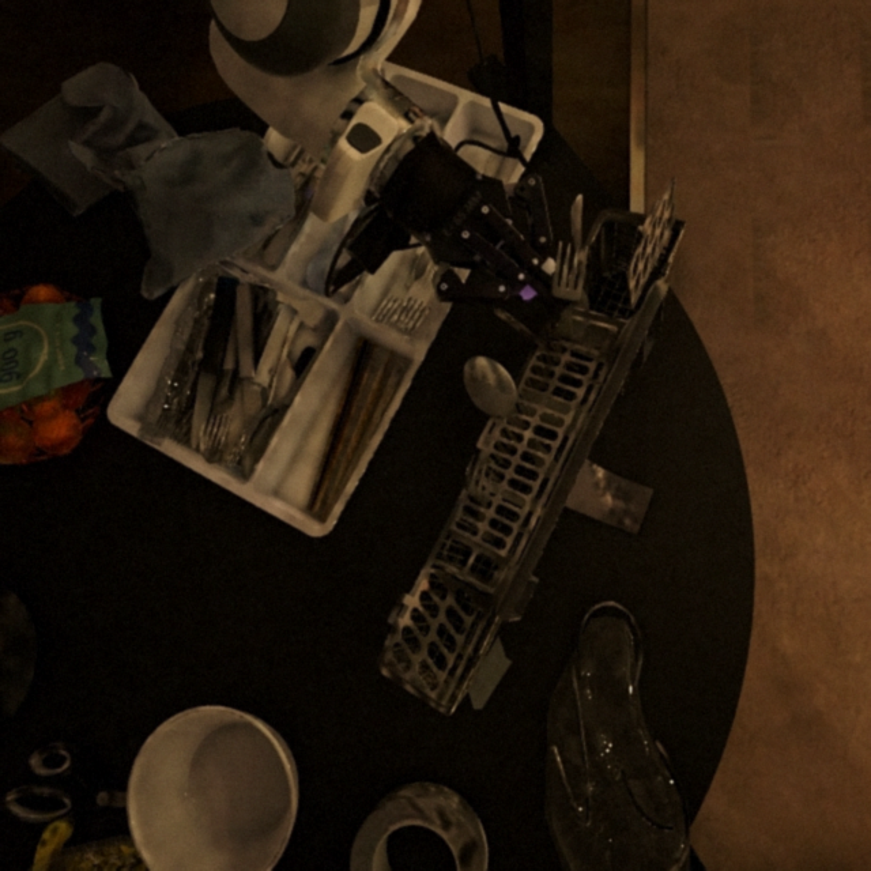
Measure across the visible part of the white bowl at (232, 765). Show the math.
Actual span ≈ 16.4 cm
Edges: (127, 788), (298, 788)
Apparent span = 298 - 127 = 171 px
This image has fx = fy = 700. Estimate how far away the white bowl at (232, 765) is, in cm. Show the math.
Depth = focal length * actual span / apparent span = 700 * 16.4 / 171 = 67.1 cm
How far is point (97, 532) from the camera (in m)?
0.79
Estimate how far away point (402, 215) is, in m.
0.57
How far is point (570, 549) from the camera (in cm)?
70.6
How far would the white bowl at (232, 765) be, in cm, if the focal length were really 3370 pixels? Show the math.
Depth = focal length * actual span / apparent span = 3370 * 16.4 / 171 = 323.2 cm
